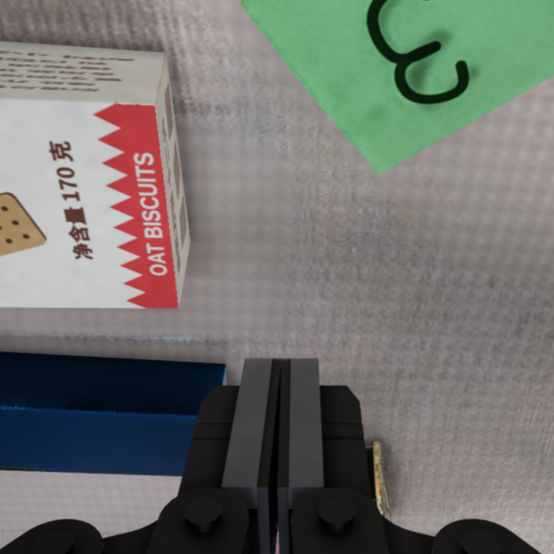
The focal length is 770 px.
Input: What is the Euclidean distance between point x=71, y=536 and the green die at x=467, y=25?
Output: The distance from point x=71, y=536 to the green die at x=467, y=25 is 16.5 cm.
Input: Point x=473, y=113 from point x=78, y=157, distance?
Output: A straight line from point x=473, y=113 to point x=78, y=157 would be 13.1 cm long.
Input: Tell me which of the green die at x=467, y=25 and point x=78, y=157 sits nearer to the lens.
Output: In this photo, of the green die at x=467, y=25 and point x=78, y=157, the one closer to the camera is the green die at x=467, y=25.
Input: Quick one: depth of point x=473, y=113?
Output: The distance from the camera to point x=473, y=113 is 22.2 cm.
